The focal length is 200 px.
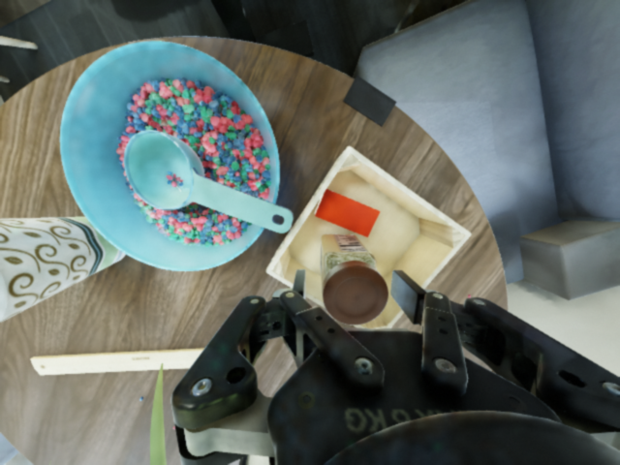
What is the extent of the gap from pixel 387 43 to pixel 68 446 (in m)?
1.28

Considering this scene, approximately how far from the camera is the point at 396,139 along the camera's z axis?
0.22m

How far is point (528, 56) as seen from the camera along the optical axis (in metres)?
0.72

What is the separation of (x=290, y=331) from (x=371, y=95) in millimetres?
228

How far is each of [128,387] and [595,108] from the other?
4.491ft

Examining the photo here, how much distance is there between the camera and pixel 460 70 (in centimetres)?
73.0

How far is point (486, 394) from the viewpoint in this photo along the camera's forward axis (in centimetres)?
6.1

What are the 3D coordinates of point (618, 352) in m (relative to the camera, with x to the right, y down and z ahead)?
(0.959, 0.372, 0.628)

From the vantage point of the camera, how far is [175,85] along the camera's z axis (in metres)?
0.17

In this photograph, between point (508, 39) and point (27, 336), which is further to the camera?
point (508, 39)

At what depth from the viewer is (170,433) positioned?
0.31 m

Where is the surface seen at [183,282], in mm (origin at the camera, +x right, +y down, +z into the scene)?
(-160, 63, 255)

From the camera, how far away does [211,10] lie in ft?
3.53

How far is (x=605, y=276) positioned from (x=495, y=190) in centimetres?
45.3

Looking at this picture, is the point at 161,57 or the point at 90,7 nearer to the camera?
the point at 161,57

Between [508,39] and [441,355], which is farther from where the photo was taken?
[508,39]

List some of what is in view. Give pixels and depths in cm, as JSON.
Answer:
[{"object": "teal measuring scoop", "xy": [182, 180], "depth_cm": 19.0}, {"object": "blue bowl", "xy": [97, 120], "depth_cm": 16.9}, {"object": "light wooden strip", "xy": [132, 359], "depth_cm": 27.6}, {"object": "coloured gravel", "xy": [202, 137], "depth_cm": 17.9}]

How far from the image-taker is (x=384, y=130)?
21.4 centimetres
